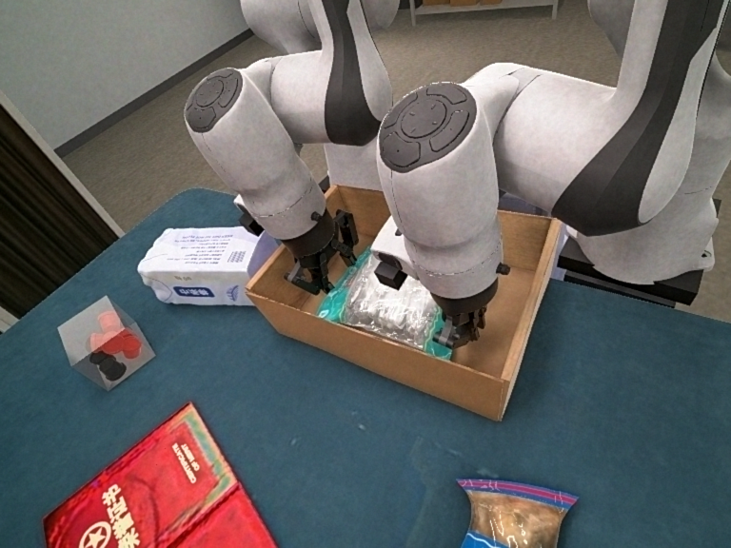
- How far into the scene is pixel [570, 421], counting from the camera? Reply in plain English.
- Its depth is about 46.6 cm.
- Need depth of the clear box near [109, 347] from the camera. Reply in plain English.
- That's 60.3 cm.
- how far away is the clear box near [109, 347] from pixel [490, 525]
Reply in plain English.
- About 56.5 cm.
